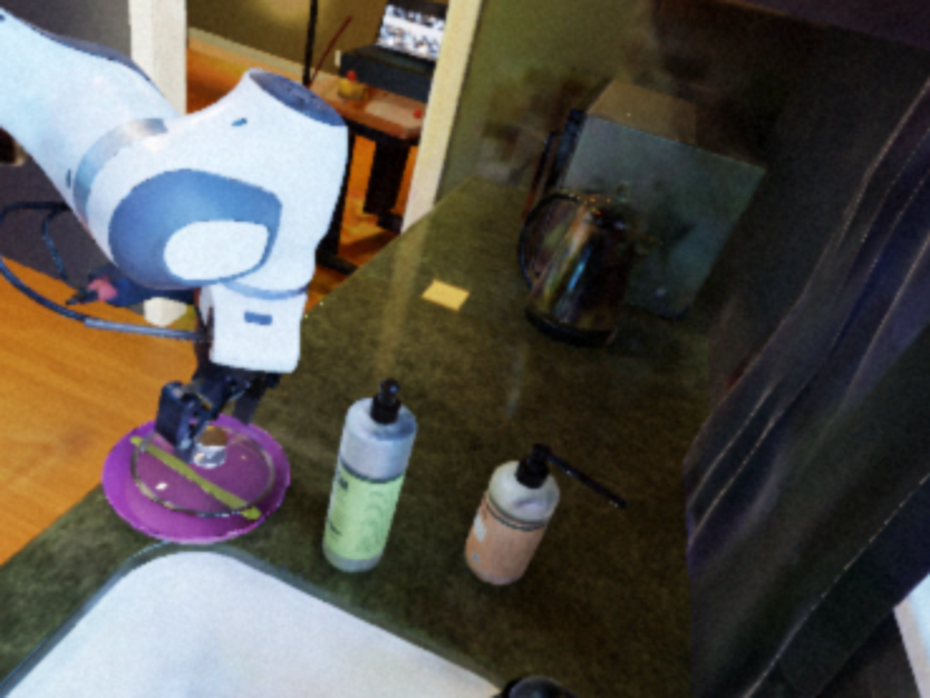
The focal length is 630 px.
Does a 1.2 inches opening suffice to grasp the green soap bottle seen at [356, 550] across its width?
no
Work out how far the green soap bottle seen at [356, 550] is from the orange soap bottle seen at [512, 512]. I need it in inches. A rough figure will do.
6
the depth at the orange soap bottle seen at [512, 512] (inches)? A rough figure will do.
23
Give the depth of the kettle seen at [575, 308] relative to the camera. I need it in inches. A rough figure will do.
41
